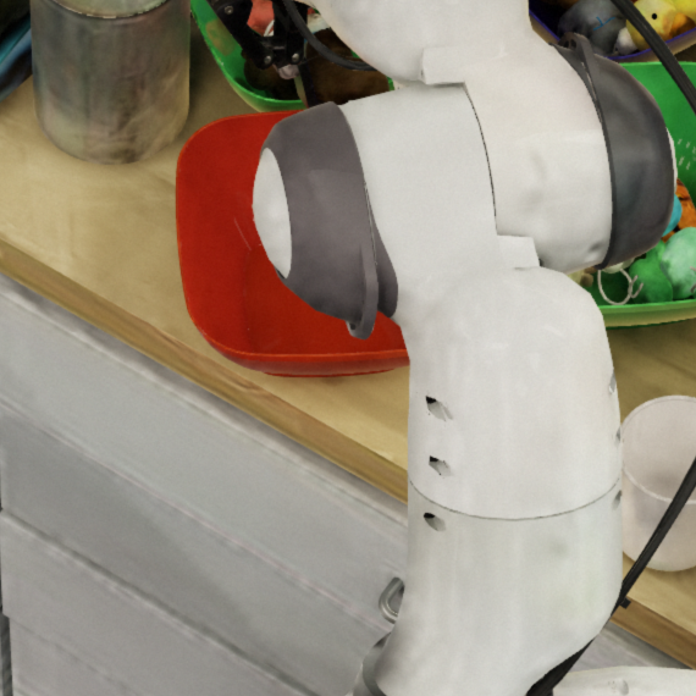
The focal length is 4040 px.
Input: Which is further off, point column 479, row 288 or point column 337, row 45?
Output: point column 337, row 45
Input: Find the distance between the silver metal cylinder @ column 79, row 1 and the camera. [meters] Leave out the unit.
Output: 2.60
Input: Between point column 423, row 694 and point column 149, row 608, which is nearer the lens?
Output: point column 423, row 694
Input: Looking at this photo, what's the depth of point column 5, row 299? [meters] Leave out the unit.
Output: 2.72
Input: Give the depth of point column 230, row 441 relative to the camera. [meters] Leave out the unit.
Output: 2.68
